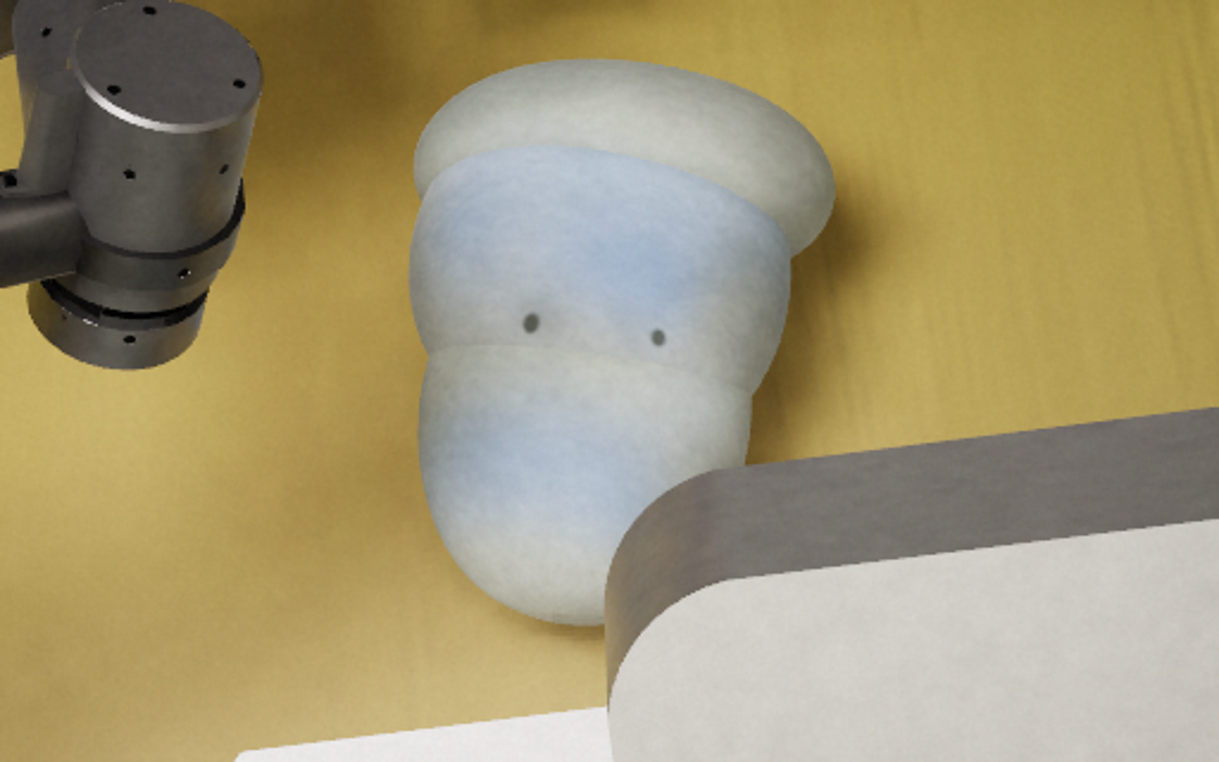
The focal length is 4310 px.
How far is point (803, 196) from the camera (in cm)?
142.4
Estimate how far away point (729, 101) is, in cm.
141.3
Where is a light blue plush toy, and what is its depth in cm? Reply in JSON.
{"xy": [603, 279], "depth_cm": 139.0}
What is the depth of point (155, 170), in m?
1.173
